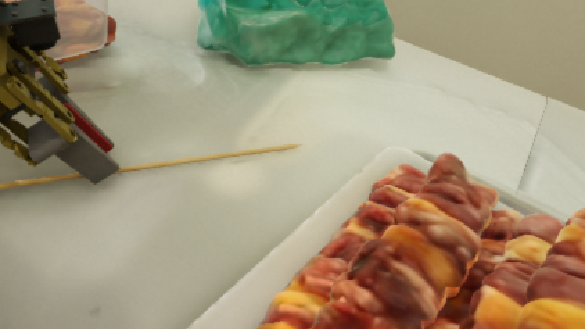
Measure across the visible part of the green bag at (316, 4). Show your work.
Actual size ≈ 23.6 cm
Endpoints: (198, 6), (385, 3)
Apparent size = √((385 - 198)² + (6 - 3)²) = 187 px
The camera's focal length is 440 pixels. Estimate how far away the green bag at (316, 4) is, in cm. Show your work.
Depth = focal length · actual size / apparent size = 440 · 23.6 / 187 = 55.5 cm
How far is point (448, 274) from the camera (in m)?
0.24
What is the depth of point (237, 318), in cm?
24.3
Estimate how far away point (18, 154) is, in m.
0.27
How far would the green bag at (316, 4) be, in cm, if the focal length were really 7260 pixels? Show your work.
Depth = focal length · actual size / apparent size = 7260 · 23.6 / 187 = 916.2 cm
